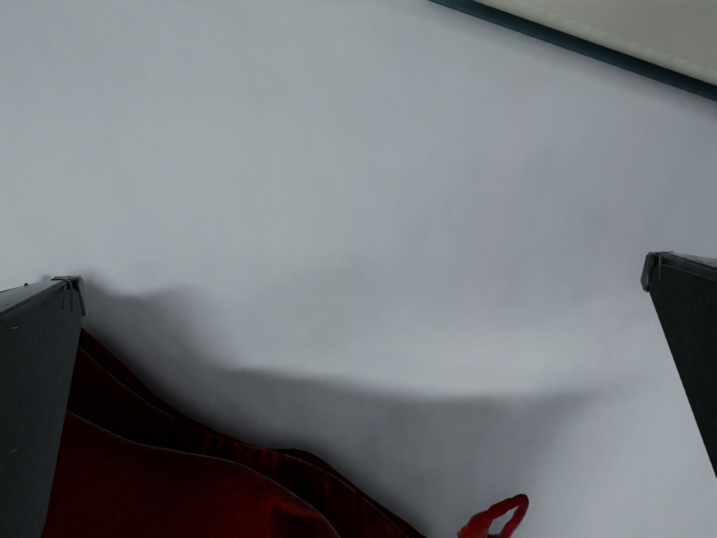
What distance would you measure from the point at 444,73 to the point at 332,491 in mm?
109

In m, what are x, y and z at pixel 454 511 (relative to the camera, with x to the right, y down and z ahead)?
(0.026, 0.065, 0.199)

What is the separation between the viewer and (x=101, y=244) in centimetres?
19.8

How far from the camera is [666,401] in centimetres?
19.5

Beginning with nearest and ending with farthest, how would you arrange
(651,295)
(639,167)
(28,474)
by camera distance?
1. (28,474)
2. (651,295)
3. (639,167)

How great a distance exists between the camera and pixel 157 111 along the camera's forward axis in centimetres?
19.6

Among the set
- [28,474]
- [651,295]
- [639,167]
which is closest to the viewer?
[28,474]

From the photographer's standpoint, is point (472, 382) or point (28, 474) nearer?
point (28, 474)

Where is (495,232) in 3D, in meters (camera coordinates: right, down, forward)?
(0.036, -0.009, 0.194)

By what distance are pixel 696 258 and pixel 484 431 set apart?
109 millimetres

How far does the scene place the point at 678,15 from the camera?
0.588 feet

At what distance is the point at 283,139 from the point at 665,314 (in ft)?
0.393

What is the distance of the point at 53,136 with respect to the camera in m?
0.197

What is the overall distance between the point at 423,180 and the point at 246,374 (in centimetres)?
7.0

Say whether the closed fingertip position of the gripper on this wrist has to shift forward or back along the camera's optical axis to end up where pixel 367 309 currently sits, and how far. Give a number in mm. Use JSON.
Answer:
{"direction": "forward", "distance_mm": 93}

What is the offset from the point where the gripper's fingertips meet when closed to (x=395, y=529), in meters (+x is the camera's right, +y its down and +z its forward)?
(0.007, 0.059, 0.068)

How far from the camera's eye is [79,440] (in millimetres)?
170

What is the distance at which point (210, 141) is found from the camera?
0.642 ft

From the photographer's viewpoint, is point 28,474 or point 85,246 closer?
point 28,474

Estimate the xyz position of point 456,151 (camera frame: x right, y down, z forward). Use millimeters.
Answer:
(26, -31, 194)

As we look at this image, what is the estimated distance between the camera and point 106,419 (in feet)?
0.602

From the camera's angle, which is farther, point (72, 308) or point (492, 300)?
point (492, 300)

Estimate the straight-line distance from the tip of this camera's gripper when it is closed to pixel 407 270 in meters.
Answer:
0.092

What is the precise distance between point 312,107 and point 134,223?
0.056 m

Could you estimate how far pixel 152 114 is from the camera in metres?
0.196

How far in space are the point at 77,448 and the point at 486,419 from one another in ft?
0.336

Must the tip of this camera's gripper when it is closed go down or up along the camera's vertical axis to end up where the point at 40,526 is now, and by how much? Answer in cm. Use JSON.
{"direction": "down", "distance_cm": 2.8}
